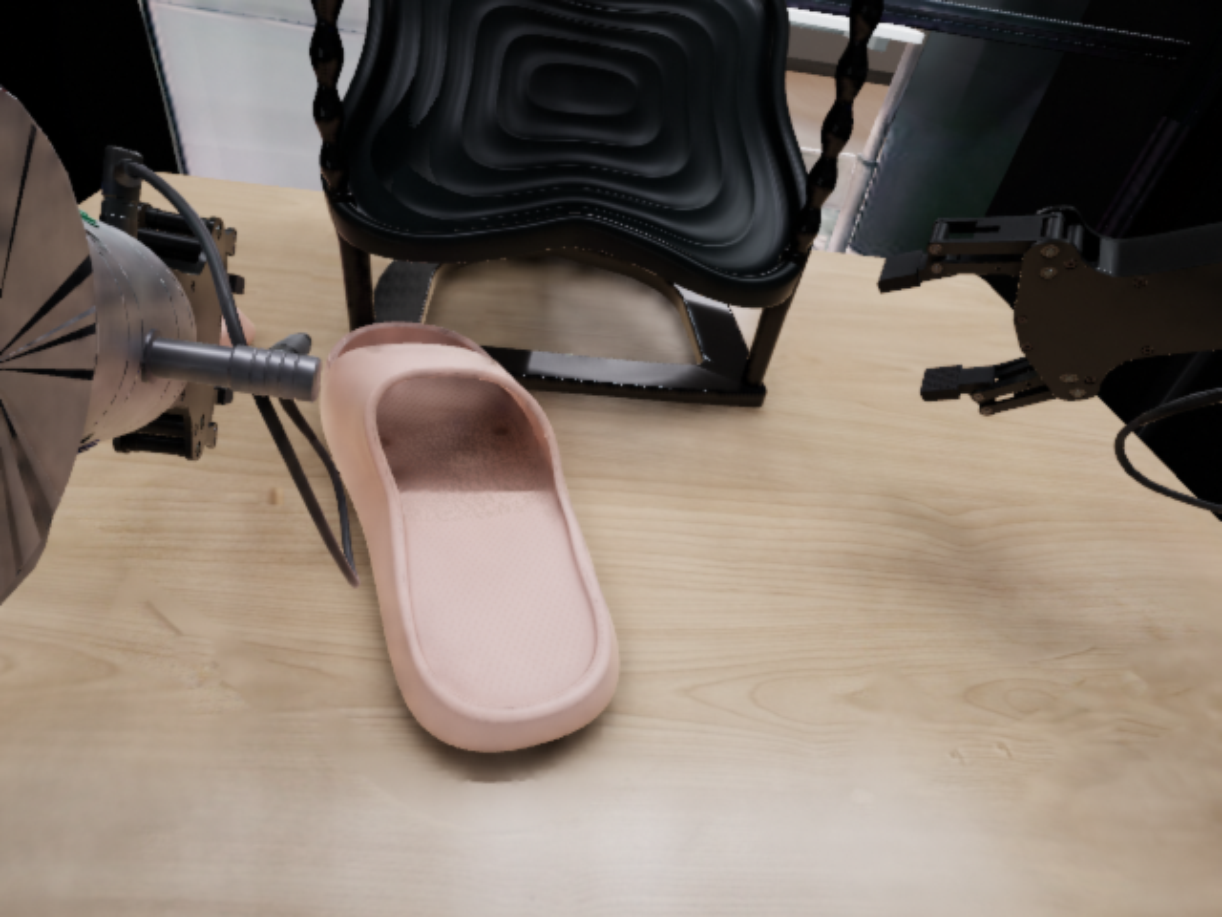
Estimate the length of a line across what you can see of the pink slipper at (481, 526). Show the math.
True size: about 9.1 cm
Edges: (370, 559), (570, 500)
Apparent size = sqrt((570 - 370)^2 + (559 - 500)^2) = 209 px
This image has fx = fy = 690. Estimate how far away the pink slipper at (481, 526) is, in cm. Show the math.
Depth = focal length * true size / apparent size = 690 * 9.1 / 209 = 30.0 cm
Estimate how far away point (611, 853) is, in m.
0.237
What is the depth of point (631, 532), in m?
0.355
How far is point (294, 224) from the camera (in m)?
0.573
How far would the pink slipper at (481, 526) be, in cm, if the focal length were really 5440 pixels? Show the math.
Depth = focal length * true size / apparent size = 5440 * 9.1 / 209 = 236.9 cm
